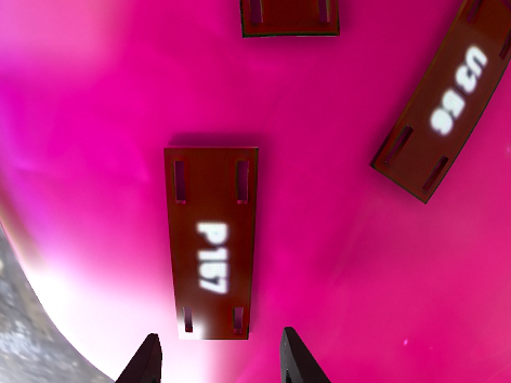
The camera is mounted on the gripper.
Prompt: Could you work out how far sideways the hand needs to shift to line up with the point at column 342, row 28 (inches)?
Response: right: 1.5

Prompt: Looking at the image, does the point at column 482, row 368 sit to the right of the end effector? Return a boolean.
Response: True

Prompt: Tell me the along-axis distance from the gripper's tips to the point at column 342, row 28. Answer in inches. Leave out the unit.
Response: 1.2

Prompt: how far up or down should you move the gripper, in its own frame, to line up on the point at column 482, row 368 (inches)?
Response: down: 3.0

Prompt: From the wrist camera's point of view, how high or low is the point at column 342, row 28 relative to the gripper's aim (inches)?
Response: up: 4.0

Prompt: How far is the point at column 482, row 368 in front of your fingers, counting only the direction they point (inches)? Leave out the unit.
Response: 0.3

